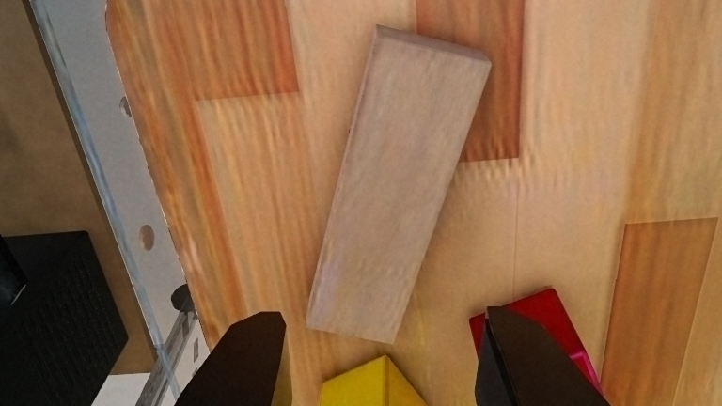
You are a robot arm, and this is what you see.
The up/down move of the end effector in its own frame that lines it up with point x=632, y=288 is 22 mm down.
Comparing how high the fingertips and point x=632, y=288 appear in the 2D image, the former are lower.
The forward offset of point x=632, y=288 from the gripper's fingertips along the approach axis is 50 mm.
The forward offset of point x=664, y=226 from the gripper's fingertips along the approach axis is 50 mm.
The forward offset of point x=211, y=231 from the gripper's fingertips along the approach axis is 52 mm.
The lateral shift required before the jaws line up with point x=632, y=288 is 83 mm right.
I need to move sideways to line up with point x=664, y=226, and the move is 87 mm right.
